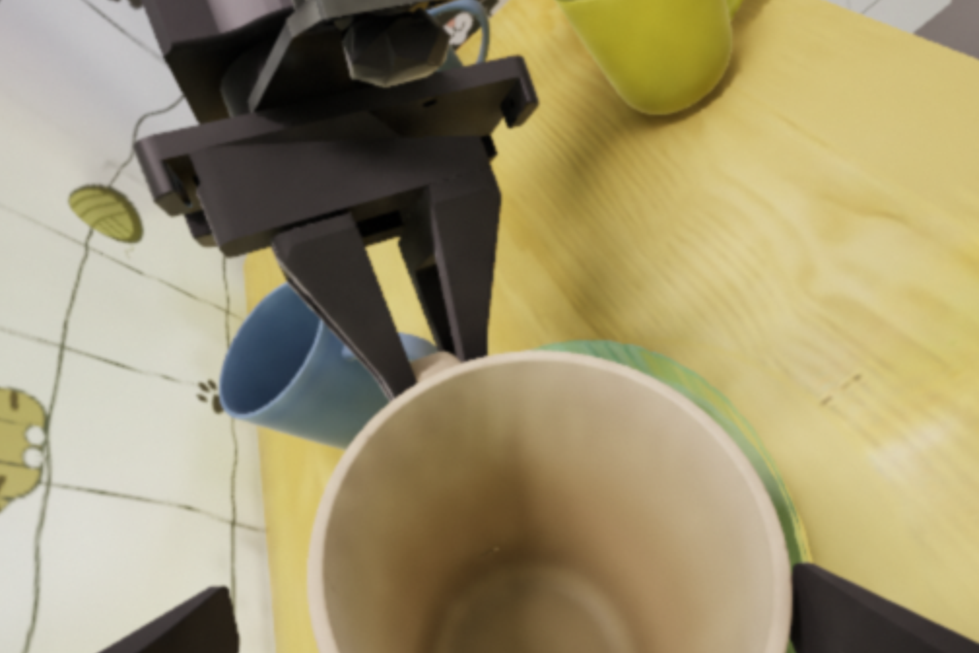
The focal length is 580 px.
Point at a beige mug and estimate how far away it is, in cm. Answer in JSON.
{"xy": [603, 556], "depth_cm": 18.4}
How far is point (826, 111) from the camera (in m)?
0.31
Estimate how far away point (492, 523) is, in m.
0.18
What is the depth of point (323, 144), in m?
0.14
